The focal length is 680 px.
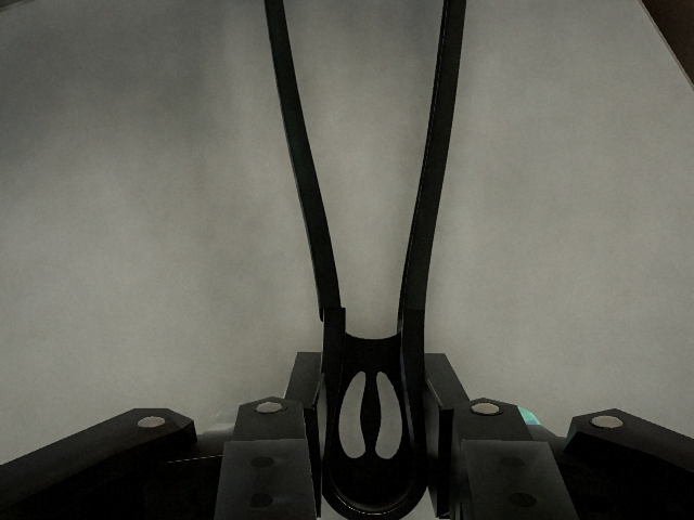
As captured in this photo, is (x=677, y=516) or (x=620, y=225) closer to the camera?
(x=677, y=516)

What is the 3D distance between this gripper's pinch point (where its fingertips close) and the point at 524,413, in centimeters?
4.3

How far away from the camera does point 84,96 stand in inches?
8.10

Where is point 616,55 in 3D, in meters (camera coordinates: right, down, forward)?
(0.083, -0.063, 0.210)

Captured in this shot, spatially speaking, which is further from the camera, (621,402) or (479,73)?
(479,73)

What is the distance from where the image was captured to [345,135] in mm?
203

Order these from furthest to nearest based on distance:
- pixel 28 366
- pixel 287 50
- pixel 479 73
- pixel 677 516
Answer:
1. pixel 479 73
2. pixel 28 366
3. pixel 287 50
4. pixel 677 516

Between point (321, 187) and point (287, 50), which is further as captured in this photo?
point (321, 187)

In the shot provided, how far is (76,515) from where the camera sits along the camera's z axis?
0.092m

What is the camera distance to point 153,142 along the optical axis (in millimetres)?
202

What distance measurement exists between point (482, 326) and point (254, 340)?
0.063 metres

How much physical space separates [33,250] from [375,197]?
9.9cm

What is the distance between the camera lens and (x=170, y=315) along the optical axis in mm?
189

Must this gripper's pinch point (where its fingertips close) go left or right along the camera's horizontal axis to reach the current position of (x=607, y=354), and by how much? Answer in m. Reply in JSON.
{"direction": "right", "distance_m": 0.067}

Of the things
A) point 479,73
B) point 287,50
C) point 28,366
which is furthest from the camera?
point 479,73

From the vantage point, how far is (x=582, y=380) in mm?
185

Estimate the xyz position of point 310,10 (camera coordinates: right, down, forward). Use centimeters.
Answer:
(-1.1, -7.9, 21.4)

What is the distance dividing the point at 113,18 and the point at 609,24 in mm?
156

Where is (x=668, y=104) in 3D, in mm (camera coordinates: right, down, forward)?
(98, -47, 206)

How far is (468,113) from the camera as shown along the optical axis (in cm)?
20.5

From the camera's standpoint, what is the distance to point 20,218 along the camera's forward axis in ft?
0.642

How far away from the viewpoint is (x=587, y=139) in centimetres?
20.3

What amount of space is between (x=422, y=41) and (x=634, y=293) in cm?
9.8

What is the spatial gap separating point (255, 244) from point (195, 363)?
0.122 ft

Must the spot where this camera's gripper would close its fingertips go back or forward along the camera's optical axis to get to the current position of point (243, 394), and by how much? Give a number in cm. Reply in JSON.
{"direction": "forward", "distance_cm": 2.4}

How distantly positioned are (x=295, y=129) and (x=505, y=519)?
108mm

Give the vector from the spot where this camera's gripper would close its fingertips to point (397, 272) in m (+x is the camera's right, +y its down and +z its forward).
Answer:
(0.009, -0.028, 0.033)
